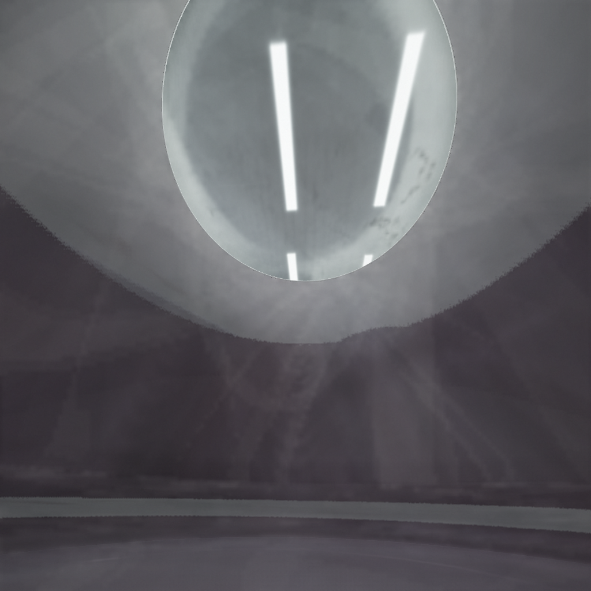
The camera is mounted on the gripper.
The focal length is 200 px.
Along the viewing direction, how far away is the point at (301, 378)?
6.6 centimeters
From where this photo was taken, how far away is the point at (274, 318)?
7.9 centimeters
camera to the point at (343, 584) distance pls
1.8 centimeters
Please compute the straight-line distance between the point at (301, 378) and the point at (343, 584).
4.8 centimeters
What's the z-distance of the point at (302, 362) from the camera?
6.9 centimeters
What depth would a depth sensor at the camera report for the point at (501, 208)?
4.7 centimeters
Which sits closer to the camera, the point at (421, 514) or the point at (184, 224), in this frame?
The point at (421, 514)
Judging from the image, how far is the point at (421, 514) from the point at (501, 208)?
6.9 centimeters
